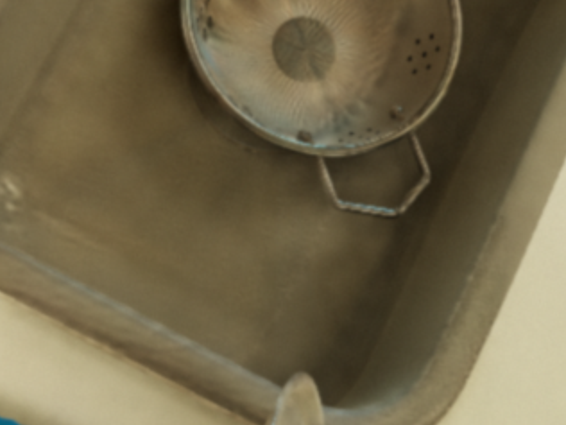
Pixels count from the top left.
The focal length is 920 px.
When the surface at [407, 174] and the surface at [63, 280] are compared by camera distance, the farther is the surface at [407, 174].
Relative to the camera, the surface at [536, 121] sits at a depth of twelve inches.
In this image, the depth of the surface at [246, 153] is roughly fourteen inches.
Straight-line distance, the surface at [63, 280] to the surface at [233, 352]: four inches.
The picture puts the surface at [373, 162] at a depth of fourteen inches.
